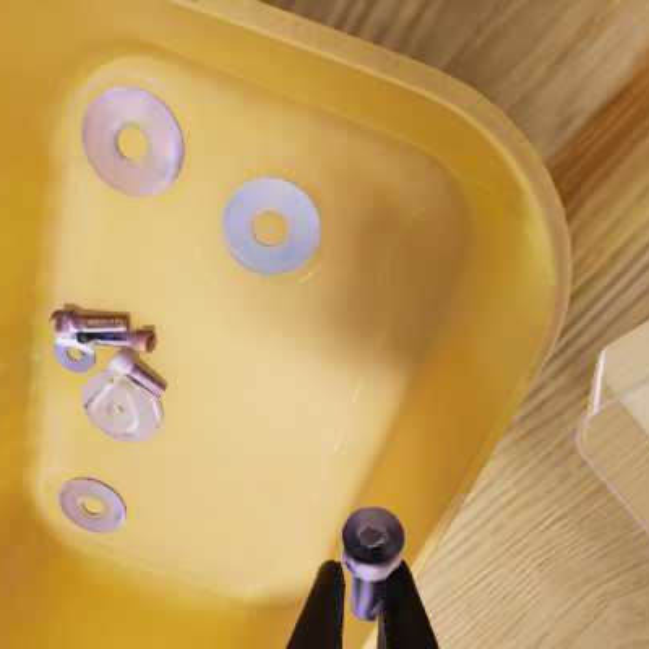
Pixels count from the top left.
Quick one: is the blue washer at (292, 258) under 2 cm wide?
No

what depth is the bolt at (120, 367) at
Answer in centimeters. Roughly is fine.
18 cm

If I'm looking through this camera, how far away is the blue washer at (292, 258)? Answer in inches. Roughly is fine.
7 in

